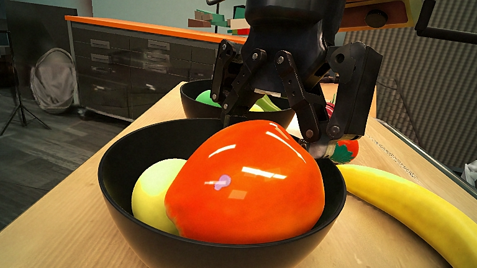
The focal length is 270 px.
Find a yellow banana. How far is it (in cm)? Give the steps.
Location: (415, 212)
Edge pixels: (402, 222), (426, 189)
Size in pixels = √((426 - 402)² + (222 - 189)²) = 41 px
Real size ≈ 3.7 cm
Depth = focal length × real size / size in pixels = 270 × 3.7 / 41 = 24.4 cm
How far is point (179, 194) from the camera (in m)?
0.136
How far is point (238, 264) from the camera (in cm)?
12.9
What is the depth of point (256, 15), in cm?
19.1
